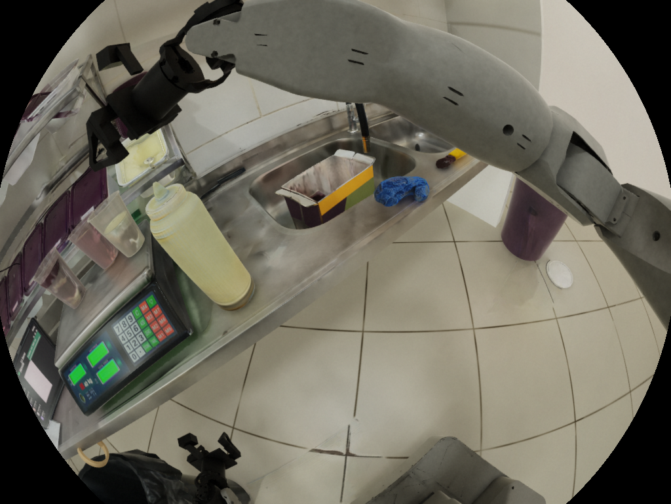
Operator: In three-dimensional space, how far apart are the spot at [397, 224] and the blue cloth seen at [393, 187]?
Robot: About 10.3 cm.
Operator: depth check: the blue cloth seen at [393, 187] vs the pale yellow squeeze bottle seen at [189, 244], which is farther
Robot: Farther: the blue cloth
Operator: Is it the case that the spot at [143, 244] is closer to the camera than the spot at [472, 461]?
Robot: Yep.
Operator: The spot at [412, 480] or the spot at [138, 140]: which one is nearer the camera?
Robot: The spot at [138, 140] is nearer the lens.
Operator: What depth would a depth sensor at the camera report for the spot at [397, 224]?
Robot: It's roughly 40.7 cm from the lens.
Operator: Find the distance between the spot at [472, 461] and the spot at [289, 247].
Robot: Estimated: 86.7 cm.
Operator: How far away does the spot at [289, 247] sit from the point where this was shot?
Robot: About 42.2 cm from the camera.
